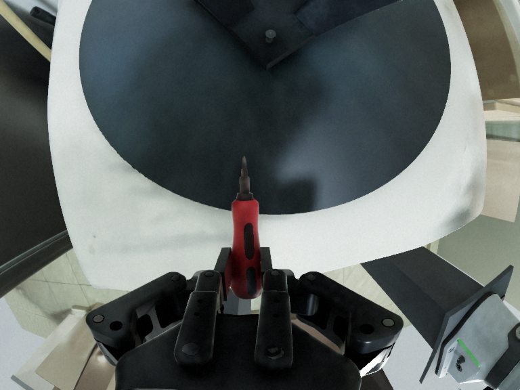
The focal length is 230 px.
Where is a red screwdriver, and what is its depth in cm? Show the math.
Pixel: (241, 269)
Edge pixels: (232, 227), (257, 227)
Span in pixels = 257 − 232 = 25 px
True span ≈ 1.7 cm
Depth = focal length × true span ÷ span in pixels = 230 × 1.7 ÷ 25 = 15.6 cm
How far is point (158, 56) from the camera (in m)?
0.162
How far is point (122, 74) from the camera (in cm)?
16.3
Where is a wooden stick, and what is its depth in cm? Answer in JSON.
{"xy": [47, 55], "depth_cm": 27.0}
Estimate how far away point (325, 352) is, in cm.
6.2
